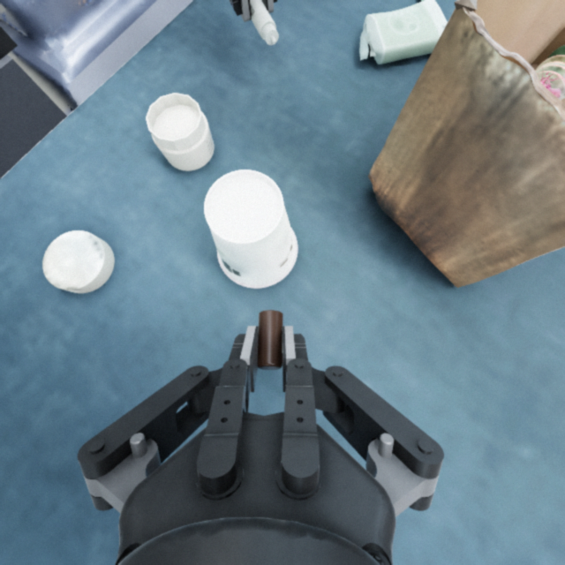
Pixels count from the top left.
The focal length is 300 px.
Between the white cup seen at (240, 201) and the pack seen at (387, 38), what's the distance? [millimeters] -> 249
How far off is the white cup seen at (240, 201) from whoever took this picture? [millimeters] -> 201
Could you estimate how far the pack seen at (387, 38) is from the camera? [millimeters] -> 299
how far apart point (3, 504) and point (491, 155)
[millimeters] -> 415
